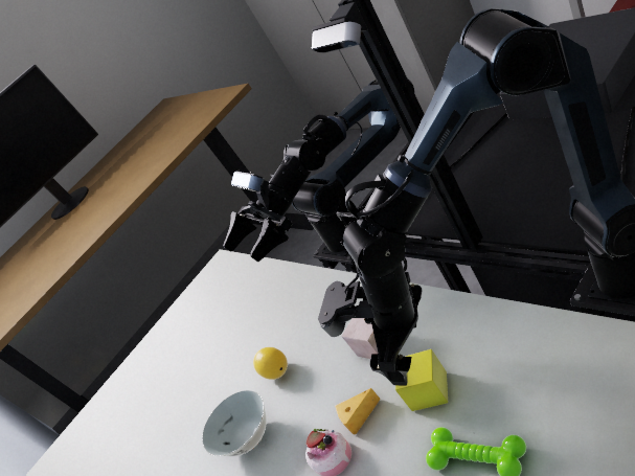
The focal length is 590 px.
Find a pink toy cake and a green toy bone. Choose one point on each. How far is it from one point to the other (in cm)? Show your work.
Pink toy cake: pixel (330, 453), depth ~ 88.2 cm
Green toy bone: pixel (440, 439), depth ~ 81.3 cm
Gap across the image ~ 15.8 cm
Depth gap = 88.2 - 81.3 = 6.9 cm
Total distance = sqrt(gap across the image**2 + depth gap**2) = sqrt(15.8**2 + 6.9**2) = 17.2 cm
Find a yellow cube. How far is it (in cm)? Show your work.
Position in the image: (430, 393)
Opposite edges: (414, 353), (427, 407)
Size in the image = sqrt((427 - 414)**2 + (407 - 353)**2) = 56 px
Real size ~ 8.4 cm
Distance from the camera = focal length * real size / size in the image = 590 * 8.4 / 56 = 88.5 cm
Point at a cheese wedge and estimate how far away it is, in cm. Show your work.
Position in the image: (349, 416)
Opposite edges: (342, 423), (374, 391)
Size in the image = sqrt((374 - 342)**2 + (423 - 391)**2) = 45 px
Real size ~ 7.2 cm
Distance from the camera = focal length * real size / size in the image = 590 * 7.2 / 45 = 94.4 cm
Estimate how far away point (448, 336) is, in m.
0.97
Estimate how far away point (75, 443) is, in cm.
131.0
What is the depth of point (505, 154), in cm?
125.0
